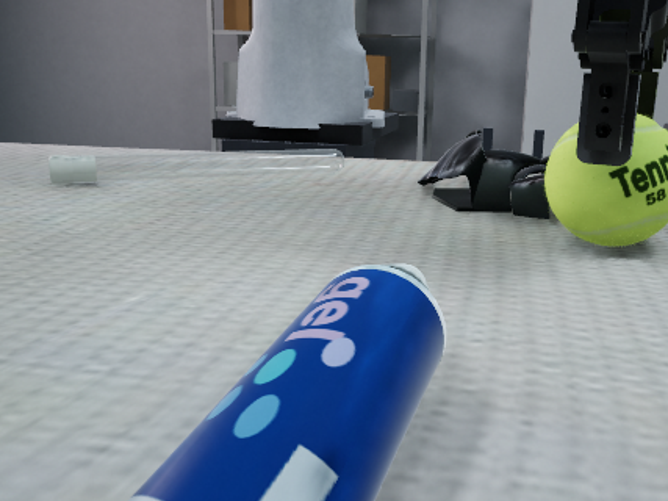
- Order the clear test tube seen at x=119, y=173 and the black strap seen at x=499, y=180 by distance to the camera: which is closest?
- The black strap.
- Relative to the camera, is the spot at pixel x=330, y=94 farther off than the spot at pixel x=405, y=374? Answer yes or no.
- Yes.
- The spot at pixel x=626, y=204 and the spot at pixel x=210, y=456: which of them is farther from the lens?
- The spot at pixel x=626, y=204.
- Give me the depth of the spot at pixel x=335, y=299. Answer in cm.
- 16 cm.
